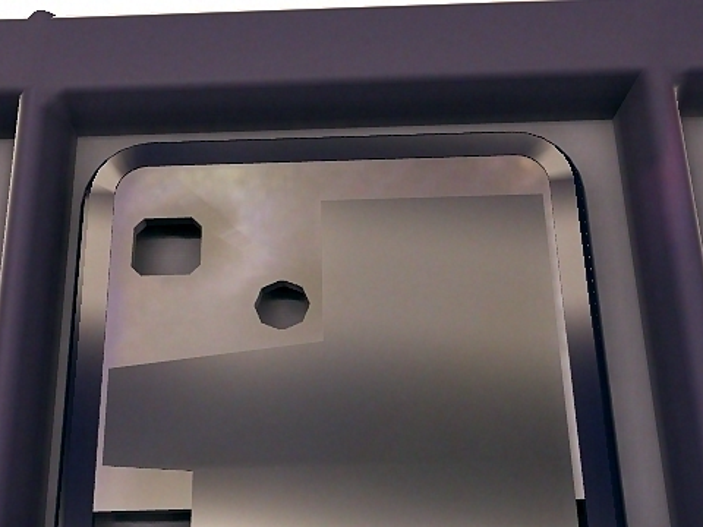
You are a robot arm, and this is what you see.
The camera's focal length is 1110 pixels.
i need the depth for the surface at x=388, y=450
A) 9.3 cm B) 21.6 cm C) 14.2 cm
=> C
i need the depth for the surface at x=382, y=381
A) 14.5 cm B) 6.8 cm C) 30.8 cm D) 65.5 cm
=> A
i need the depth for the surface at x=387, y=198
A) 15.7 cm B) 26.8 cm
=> A
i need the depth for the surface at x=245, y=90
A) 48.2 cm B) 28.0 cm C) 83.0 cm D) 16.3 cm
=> D
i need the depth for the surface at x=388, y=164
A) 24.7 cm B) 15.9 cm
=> B
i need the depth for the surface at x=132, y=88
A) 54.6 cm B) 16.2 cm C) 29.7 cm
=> B
